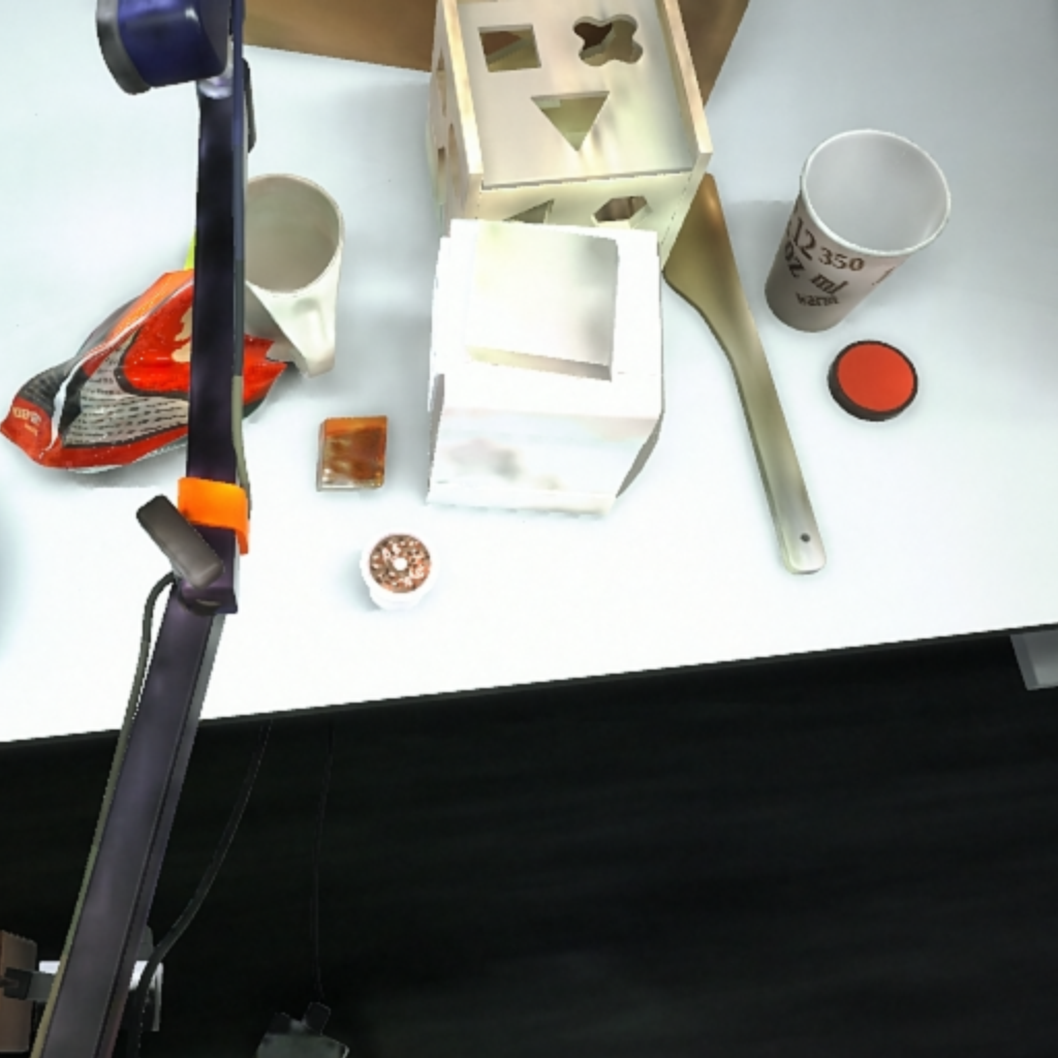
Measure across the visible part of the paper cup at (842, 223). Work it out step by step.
True size ≈ 8.3 cm
Edge pixels: (801, 175), (888, 276)
Size in pixels = √((888 − 801)² + (276 − 175)²) = 133 px
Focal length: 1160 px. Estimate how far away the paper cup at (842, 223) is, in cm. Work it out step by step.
Distance from the camera = focal length × true size / size in pixels = 1160 × 8.3 / 133 = 72.4 cm
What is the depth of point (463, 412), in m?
0.620
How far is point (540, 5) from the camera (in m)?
0.705
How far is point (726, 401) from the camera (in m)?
0.765
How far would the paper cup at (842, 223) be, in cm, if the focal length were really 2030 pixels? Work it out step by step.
Distance from the camera = focal length × true size / size in pixels = 2030 × 8.3 / 133 = 126.7 cm
